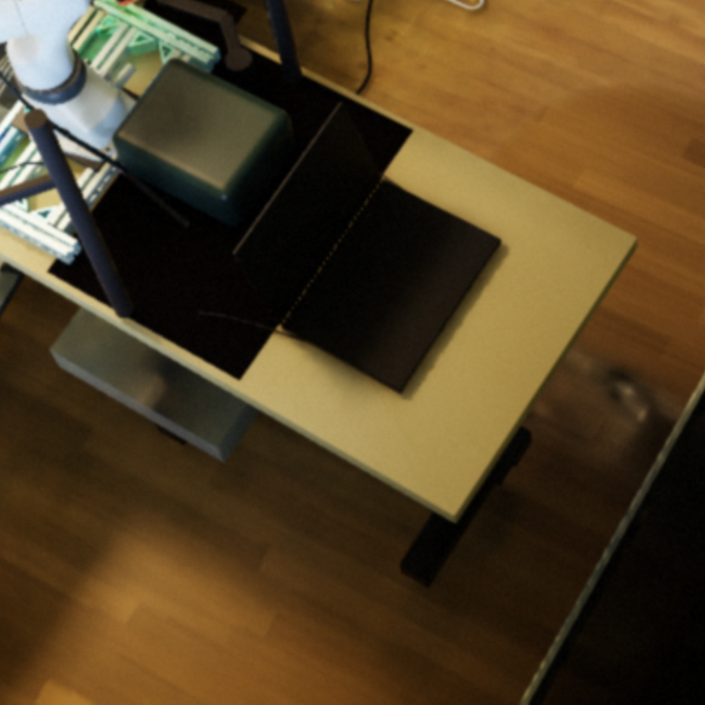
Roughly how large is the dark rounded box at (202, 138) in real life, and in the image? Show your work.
True span ~ 28.5 cm
Opposite edges: (135, 103), (274, 177)
Span in pixels = sqrt((274 - 135)**2 + (177 - 103)**2) = 157 px
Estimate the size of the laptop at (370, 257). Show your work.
True span ~ 38.9 cm
Opposite edges: (276, 190), (453, 316)
Span in pixels = sqrt((453 - 276)**2 + (316 - 190)**2) = 217 px
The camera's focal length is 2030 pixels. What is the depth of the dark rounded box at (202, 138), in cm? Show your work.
Distance from the camera = focal length * true span / span in pixels = 2030 * 28.5 / 157 = 368.5 cm
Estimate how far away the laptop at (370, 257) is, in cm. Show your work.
Distance from the camera = focal length * true span / span in pixels = 2030 * 38.9 / 217 = 363.9 cm
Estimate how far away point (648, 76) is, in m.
4.546
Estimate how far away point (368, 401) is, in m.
3.523
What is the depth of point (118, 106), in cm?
372.5
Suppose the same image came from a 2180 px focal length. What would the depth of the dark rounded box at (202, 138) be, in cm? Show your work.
Distance from the camera = focal length * true span / span in pixels = 2180 * 28.5 / 157 = 395.7 cm
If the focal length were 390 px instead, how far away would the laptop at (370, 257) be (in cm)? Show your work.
Distance from the camera = focal length * true span / span in pixels = 390 * 38.9 / 217 = 69.9 cm
